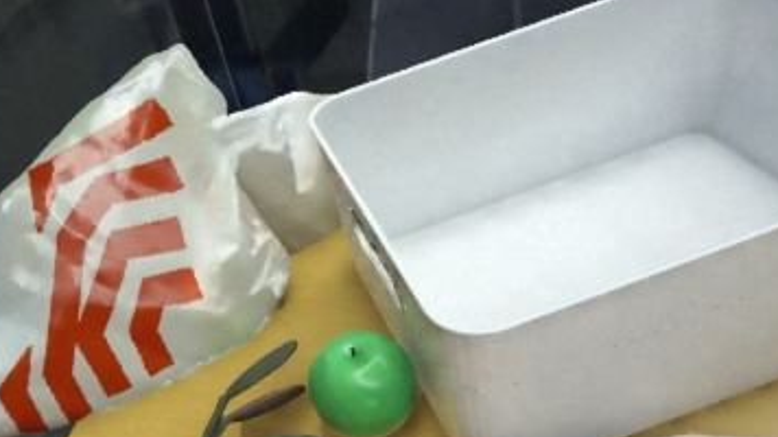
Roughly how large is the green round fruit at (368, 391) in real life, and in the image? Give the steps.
Physical span ≈ 7.7 cm
Endpoints: (323, 346), (402, 424)
Apparent span = √((402 - 323)² + (424 - 346)²) = 111 px
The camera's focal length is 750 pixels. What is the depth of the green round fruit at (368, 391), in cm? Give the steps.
Depth = focal length · physical span / apparent span = 750 · 7.7 / 111 = 52.0 cm
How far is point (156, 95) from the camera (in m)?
0.651
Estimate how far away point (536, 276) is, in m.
0.632
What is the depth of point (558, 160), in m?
0.700
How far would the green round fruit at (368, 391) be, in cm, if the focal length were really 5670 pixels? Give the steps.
Depth = focal length · physical span / apparent span = 5670 · 7.7 / 111 = 393.3 cm
